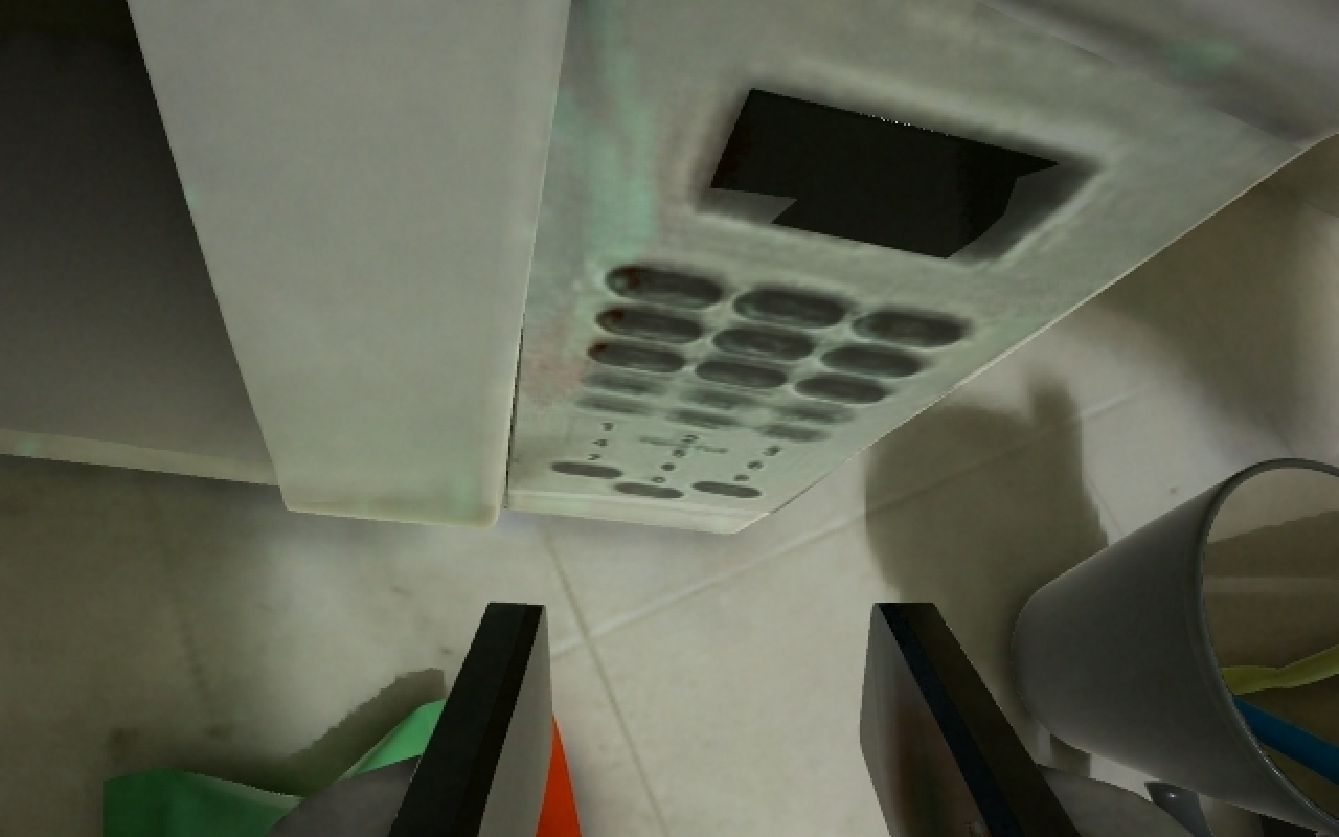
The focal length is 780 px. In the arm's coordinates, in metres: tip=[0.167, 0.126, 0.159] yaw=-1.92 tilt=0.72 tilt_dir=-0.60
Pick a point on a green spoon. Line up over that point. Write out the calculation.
Green spoon: pixel (1252, 681)
Where the gripper would land: (575, 691)
Gap right in the image ≈ 0.202 m
Gap up in the image ≈ 0.004 m
Image right, in the arm's axes = (cos(yaw), sin(yaw)) = (cos(-1.92), sin(-1.92)) = (-0.342, -0.940)
Image up, in the arm's axes = (-sin(yaw), cos(yaw)) = (0.940, -0.342)
Move = gap right × image right + gap up × image up = 0.202 × (-0.342, -0.940) + 0.004 × (0.940, -0.342) = (-0.065, -0.191) m
New position = tip + move = (0.167, 0.126) + (-0.065, -0.191) = (0.102, -0.065) m
Length of the move = √((-0.065)² + (-0.191)²) = 0.202 m
Lined up to begin with (within 0.02 m)? 0.202 ≥ 0.02, so no
